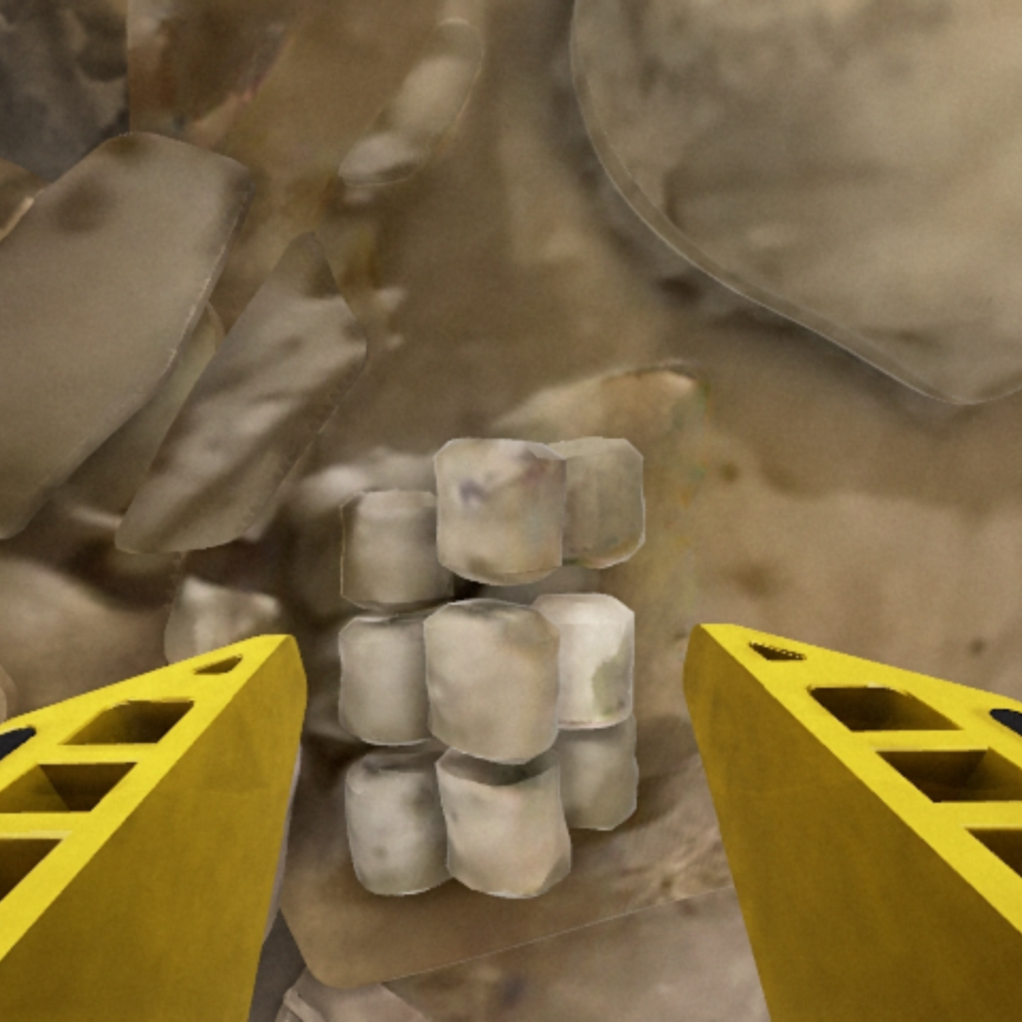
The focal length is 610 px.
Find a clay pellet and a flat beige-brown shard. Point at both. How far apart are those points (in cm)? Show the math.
Clay pellet: pixel (482, 654), depth ≈ 18.6 cm
Flat beige-brown shard: pixel (96, 284), depth ≈ 18.7 cm
Difference in the image plane ≈ 16.3 cm
Depth difference = 18.7 − 18.6 = 0.1 cm
Straight-line distance = √(difference in the image plane² + depth difference²) = √(16.3² + 0.1²) = 16.3 cm
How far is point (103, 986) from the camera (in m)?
0.051
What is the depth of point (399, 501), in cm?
21.1
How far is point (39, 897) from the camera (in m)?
0.046
